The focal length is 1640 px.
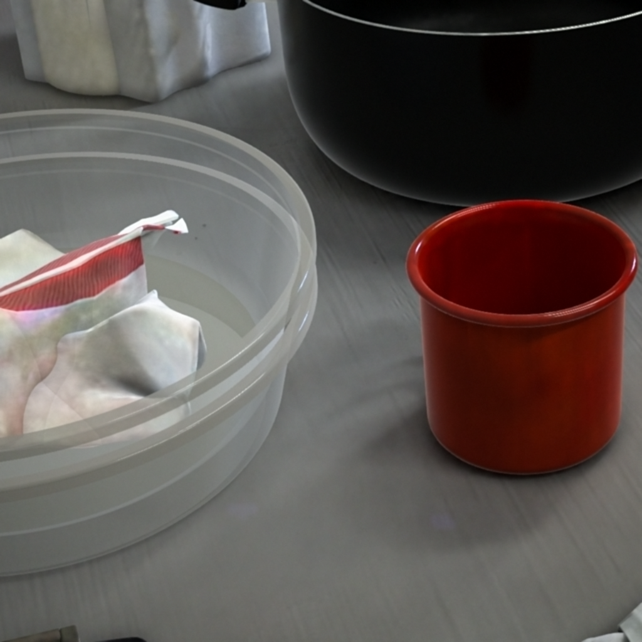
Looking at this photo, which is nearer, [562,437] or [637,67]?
[562,437]

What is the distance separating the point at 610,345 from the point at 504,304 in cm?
7.6

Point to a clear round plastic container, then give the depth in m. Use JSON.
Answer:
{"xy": [102, 519], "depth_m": 0.617}

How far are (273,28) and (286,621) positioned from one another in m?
0.543

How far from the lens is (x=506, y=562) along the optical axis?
24.35 inches

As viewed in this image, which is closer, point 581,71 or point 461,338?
point 461,338

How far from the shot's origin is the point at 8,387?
638 mm

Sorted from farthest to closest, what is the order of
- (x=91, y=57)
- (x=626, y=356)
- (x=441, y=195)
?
(x=91, y=57) > (x=441, y=195) > (x=626, y=356)

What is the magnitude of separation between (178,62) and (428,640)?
49.0 centimetres

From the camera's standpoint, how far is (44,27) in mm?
981

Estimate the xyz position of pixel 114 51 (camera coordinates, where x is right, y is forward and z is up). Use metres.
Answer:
(-0.122, 0.972, 0.160)

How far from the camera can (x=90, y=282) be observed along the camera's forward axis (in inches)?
25.94

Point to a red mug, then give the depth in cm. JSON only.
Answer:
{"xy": [503, 282], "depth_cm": 69.8}

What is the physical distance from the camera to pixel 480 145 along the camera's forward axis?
796 mm

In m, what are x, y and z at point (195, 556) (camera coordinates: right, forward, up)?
(-0.049, 0.636, -0.091)

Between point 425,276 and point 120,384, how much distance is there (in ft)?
0.433

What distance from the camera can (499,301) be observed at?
0.704 metres

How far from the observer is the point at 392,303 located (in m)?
0.774

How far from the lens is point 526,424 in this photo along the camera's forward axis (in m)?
0.641
